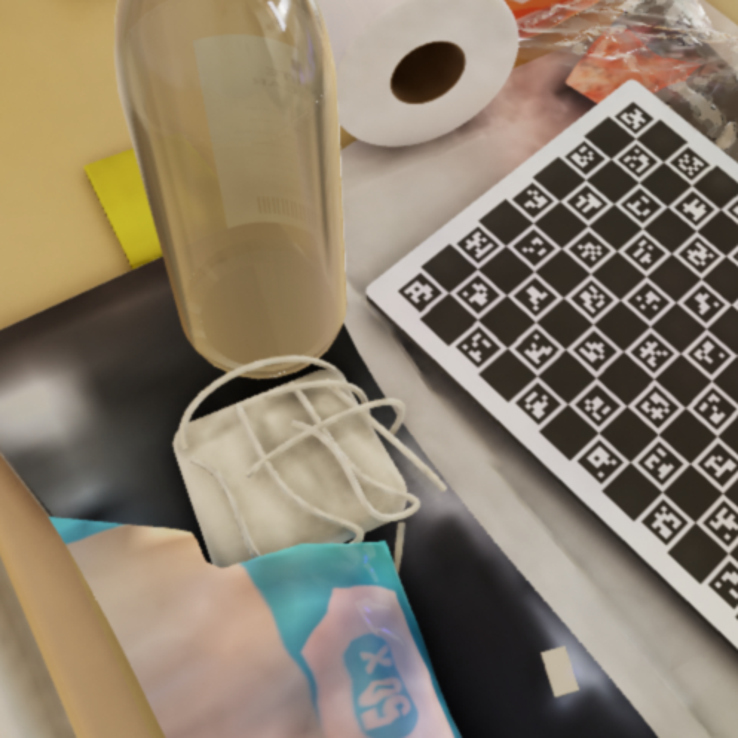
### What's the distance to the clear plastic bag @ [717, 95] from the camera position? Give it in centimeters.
61.0 centimetres

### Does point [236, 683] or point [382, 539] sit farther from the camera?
point [382, 539]

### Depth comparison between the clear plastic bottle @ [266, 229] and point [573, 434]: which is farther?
point [573, 434]

